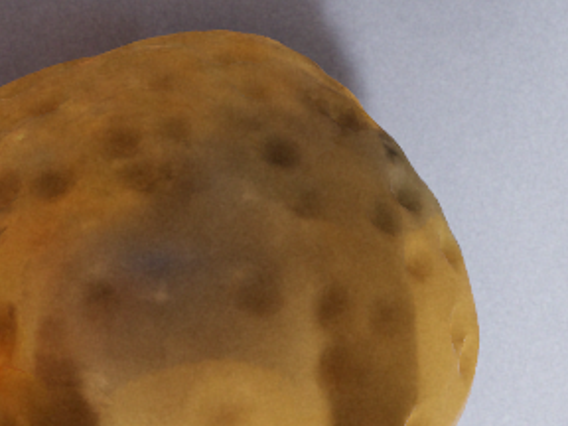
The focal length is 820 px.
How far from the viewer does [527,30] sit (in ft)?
0.656

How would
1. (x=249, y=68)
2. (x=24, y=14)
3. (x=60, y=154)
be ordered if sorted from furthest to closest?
(x=24, y=14), (x=249, y=68), (x=60, y=154)

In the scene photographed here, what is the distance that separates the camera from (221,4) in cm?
19.4

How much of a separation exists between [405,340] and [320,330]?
0.017 meters

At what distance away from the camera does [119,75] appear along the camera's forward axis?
0.436ft

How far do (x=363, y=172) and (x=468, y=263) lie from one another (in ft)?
0.304

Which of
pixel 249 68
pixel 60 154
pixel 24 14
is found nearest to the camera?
pixel 60 154

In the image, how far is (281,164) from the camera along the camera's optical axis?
123 millimetres

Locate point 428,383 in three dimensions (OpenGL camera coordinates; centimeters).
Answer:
(2.2, -2.6, -12.8)

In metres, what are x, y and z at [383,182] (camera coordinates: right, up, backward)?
(0.016, 0.005, -0.133)

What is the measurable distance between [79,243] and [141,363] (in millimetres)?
18

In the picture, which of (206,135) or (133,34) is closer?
(206,135)

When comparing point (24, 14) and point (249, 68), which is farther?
point (24, 14)

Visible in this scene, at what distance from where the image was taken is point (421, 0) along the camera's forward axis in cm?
19.6

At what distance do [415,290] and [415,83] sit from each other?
0.282 ft

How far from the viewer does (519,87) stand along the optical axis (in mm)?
203

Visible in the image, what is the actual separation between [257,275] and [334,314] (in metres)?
0.013

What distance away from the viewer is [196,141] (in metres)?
0.120

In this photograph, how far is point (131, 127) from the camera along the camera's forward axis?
121mm

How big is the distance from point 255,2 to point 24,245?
105mm

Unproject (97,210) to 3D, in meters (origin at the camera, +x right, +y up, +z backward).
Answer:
(-0.025, 0.000, -0.110)

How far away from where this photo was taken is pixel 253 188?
117 millimetres
